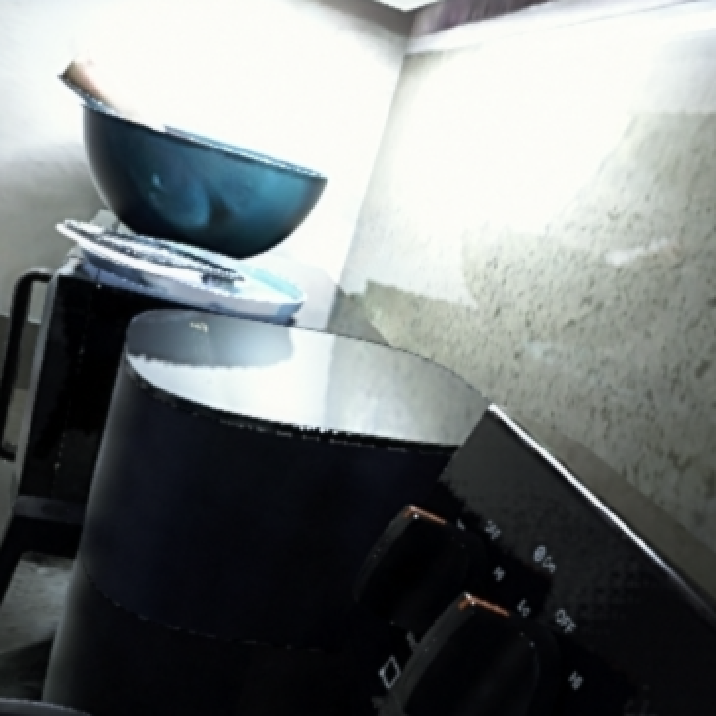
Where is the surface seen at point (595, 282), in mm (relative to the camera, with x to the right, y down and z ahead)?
(159, -49, 598)

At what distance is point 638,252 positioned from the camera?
1.829 feet

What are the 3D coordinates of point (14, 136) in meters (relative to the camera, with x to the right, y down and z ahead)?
(-0.454, -0.288, 1.155)

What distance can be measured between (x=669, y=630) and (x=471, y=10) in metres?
0.866

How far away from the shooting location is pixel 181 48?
3.850ft

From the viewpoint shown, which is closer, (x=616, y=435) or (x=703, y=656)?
(x=703, y=656)

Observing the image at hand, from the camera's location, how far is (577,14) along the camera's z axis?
2.402ft

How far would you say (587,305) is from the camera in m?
0.600

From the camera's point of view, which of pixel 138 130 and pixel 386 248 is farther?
pixel 386 248

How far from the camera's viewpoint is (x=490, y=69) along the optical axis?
2.934 ft

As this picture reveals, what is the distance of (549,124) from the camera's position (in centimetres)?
73.0

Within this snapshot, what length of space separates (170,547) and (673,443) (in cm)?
28.6

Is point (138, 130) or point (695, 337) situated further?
point (138, 130)

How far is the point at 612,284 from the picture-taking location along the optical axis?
22.68 inches

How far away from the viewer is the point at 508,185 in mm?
780

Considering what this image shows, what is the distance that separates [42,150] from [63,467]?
565 millimetres

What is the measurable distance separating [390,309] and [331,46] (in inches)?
16.36

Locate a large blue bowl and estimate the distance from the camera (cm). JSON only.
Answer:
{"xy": [158, 178], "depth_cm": 90.5}
